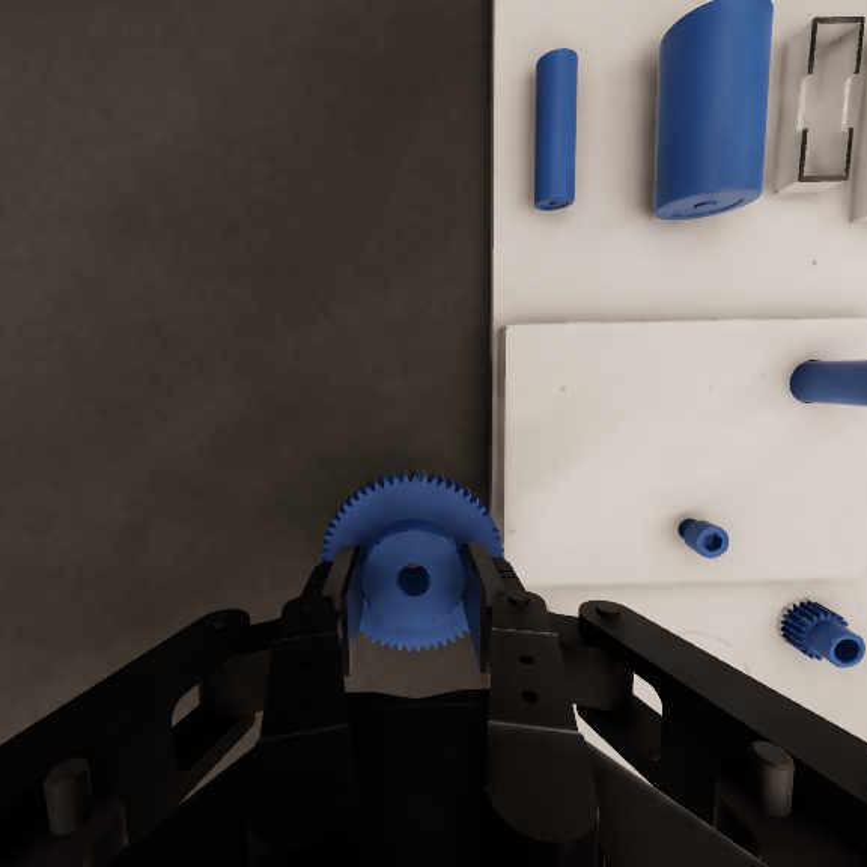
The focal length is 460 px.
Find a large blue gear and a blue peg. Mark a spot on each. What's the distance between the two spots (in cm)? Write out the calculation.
Large blue gear: pixel (434, 514), depth: about 15.4 cm
Blue peg: pixel (855, 390), depth: about 15.4 cm
Gap across the image: about 14.7 cm
Depth gap = 15.4 - 15.4 = 0.0 cm
Straight-line distance = sqrt(gap across the image^2 + depth gap^2) = sqrt(14.7^2 + 0.0^2) = 14.7 cm
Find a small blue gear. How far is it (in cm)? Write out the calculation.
Pixel: (830, 640)
Opposite edges: (810, 657), (836, 613)
Span in pixels = sqrt((836 - 810)^2 + (657 - 613)^2) = 51 px
Real span: about 2.2 cm
Depth = focal length * real span / span in pixels = 460 * 2.2 / 51 = 19.8 cm
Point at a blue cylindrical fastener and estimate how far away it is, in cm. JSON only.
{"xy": [703, 530], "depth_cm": 17.2}
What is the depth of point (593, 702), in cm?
9.9
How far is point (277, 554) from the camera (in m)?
0.208
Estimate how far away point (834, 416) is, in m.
0.182
